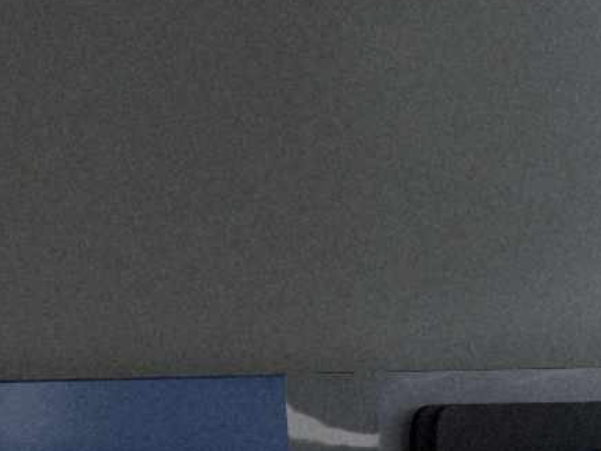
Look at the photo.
Euclidean the surface at (128, 339)–the surface at (131, 68) (cm) ... 6.3
closer to viewer the surface at (410, 247) vs the surface at (128, 339) ... surface at (128, 339)
Euclidean the surface at (219, 145)–the surface at (81, 340) (cm) ... 6.5
the surface at (197, 373) depth value (cm) ... 27.4
depth reading for the surface at (281, 398) (cm) ... 26.1
closer to camera (the surface at (219, 145) vs the surface at (81, 340)) ... surface at (81, 340)
